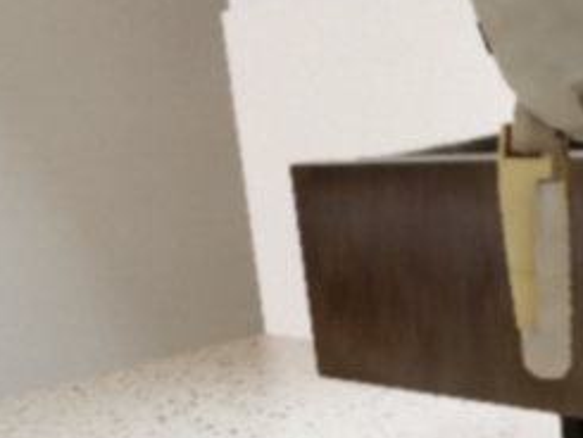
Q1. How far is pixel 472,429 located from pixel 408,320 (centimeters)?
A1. 152.7cm.

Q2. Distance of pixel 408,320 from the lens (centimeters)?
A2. 90.9cm.

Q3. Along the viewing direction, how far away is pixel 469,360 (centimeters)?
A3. 87.2cm.

